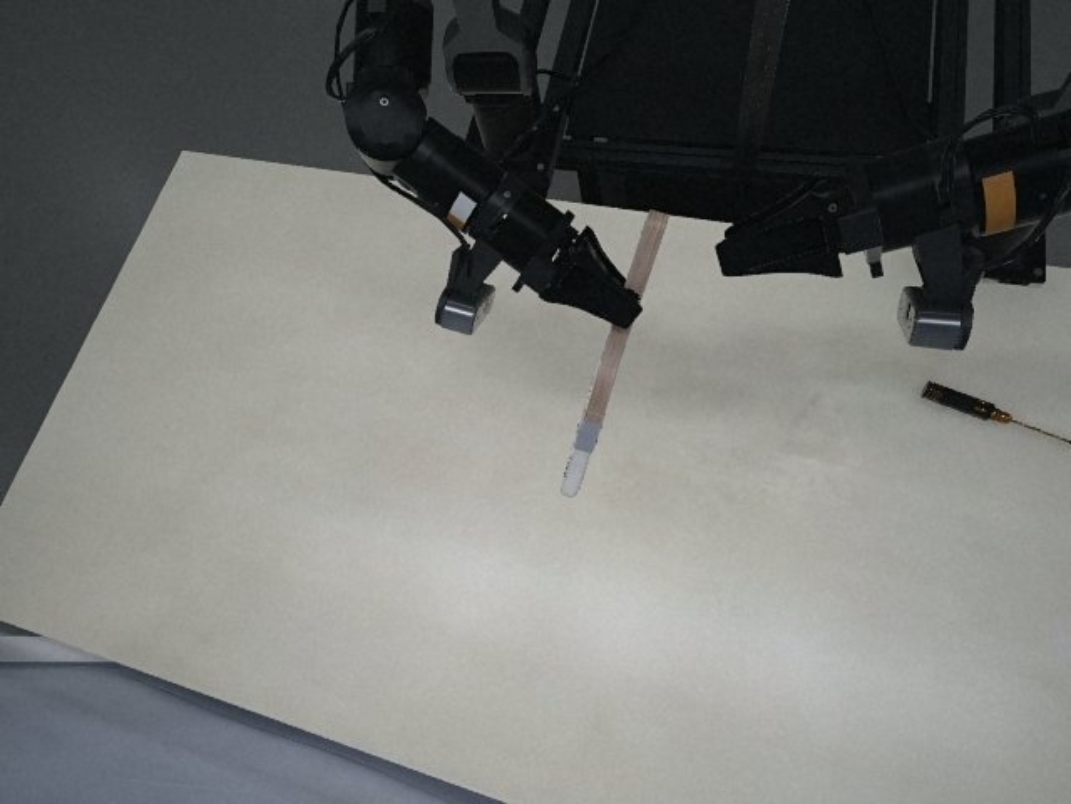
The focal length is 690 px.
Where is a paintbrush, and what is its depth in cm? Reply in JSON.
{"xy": [606, 371], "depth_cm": 55.2}
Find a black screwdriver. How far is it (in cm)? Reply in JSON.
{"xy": [954, 397], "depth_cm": 72.0}
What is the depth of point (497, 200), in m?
0.504
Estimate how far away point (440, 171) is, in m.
0.500
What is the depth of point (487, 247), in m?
0.524
